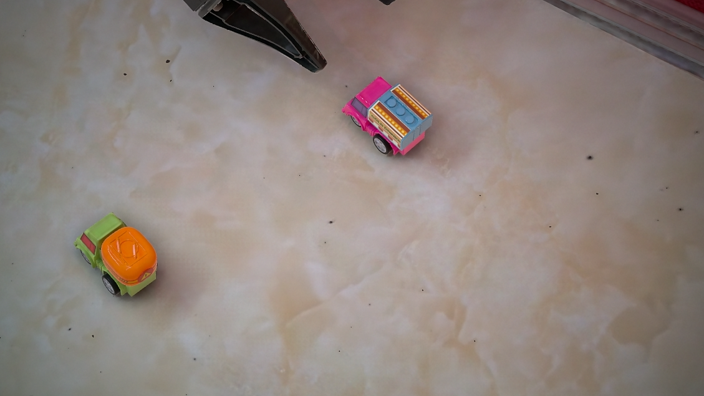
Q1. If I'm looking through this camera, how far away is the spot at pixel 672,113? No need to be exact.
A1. 1.4 metres

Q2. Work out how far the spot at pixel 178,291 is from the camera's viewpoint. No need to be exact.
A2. 1.3 metres

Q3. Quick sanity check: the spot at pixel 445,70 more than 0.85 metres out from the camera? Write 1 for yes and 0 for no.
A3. 1

